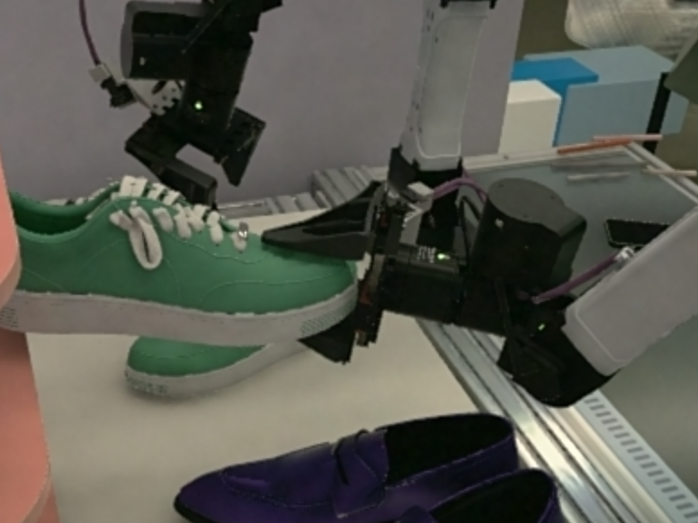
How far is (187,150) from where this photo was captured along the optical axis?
4.366 feet

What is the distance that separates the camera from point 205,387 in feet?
3.131

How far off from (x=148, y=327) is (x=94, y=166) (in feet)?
2.216

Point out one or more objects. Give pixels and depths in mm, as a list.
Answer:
- green shoe (47, 302): 666 mm

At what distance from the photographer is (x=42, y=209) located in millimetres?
686

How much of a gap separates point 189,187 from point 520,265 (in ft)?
1.326

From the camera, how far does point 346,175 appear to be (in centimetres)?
143.0

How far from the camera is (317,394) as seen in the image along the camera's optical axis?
3.199ft

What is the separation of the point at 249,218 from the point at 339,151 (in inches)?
8.43

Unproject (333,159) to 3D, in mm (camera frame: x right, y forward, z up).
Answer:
(-25, 1424, 157)

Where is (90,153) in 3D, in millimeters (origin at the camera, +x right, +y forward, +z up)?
(-362, 1282, 151)

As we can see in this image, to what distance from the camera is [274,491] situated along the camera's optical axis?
2.558 feet

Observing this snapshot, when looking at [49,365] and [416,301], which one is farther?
[49,365]

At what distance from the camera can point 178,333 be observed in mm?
678

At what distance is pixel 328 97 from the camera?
1366 millimetres

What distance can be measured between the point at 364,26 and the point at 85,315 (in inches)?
30.85
